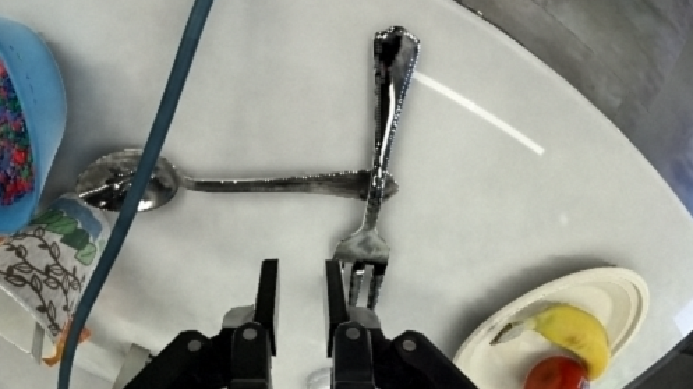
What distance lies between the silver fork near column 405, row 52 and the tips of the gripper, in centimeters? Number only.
12.8
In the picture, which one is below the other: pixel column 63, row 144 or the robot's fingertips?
the robot's fingertips
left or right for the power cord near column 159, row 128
left
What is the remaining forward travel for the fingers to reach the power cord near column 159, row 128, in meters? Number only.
0.034
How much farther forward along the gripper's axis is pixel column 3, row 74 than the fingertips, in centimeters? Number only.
5.3
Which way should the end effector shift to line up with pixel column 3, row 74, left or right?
left
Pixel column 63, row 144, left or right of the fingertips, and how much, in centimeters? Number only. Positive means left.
18.1
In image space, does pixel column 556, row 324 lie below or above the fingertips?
below
